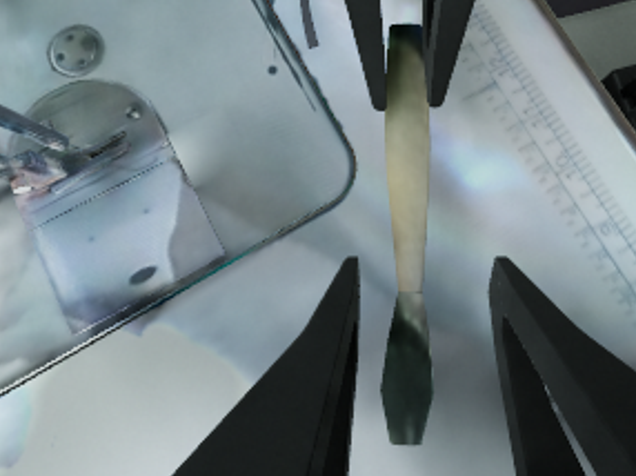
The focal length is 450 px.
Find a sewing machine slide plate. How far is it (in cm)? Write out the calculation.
Location: (154, 245)
Edge pixels: (50, 284), (202, 206)
Apparent size = sqrt((202 - 50)**2 + (284 - 206)**2) = 171 px
Physical size ~ 6.4 cm
Depth = focal length * physical size / apparent size = 450 * 6.4 / 171 = 16.8 cm
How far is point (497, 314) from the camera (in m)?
0.11
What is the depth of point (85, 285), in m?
0.17
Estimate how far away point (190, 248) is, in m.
0.18
